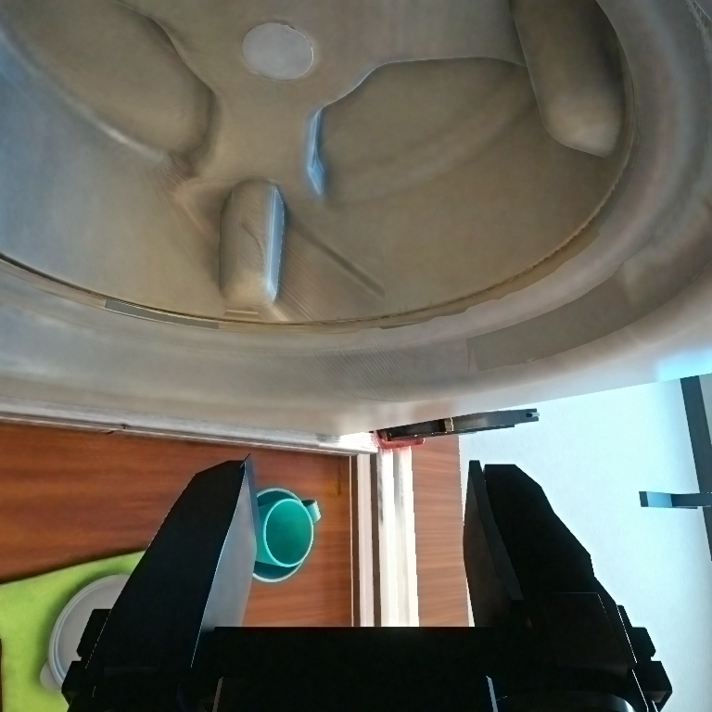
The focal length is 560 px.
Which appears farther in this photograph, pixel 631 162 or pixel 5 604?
pixel 5 604

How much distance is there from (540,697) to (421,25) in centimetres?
20.9

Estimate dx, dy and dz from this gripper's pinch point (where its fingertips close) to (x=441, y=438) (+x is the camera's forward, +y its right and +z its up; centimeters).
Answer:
(43.6, 8.6, -5.3)

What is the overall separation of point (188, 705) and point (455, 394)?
215 mm

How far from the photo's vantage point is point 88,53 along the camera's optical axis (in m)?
0.23

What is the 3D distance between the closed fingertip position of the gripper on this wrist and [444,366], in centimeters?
16.3

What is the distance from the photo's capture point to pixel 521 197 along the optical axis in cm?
24.5

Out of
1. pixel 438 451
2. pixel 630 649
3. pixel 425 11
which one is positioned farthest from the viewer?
pixel 438 451

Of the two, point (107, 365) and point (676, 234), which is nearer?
point (676, 234)

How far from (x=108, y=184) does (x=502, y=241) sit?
0.19 m

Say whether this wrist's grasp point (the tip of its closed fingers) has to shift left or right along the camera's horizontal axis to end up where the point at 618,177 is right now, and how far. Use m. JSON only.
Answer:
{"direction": "right", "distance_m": 0.081}

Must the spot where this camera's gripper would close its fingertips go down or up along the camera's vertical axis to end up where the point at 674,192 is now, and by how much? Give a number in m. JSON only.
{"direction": "up", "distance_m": 0.078}

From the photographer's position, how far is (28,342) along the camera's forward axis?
0.808 feet

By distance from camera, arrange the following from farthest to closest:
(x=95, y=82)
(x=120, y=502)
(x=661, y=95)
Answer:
(x=120, y=502), (x=95, y=82), (x=661, y=95)

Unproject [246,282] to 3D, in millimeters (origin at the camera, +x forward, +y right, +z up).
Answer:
(284, -56, 37)

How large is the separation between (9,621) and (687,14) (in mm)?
366

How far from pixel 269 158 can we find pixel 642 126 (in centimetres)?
18.0

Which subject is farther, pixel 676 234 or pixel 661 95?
pixel 676 234

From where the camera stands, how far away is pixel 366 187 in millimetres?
312

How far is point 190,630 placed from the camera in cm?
8.9

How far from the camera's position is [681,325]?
7.41 inches

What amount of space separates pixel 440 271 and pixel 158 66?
6.15 inches

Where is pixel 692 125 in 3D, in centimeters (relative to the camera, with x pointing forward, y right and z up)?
(13.4, 8.0, 5.5)

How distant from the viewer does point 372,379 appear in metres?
0.30

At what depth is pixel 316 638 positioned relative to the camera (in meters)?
0.10

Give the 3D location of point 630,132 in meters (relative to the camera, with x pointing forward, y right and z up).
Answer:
(0.156, 0.076, 0.062)

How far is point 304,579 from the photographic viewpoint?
424mm
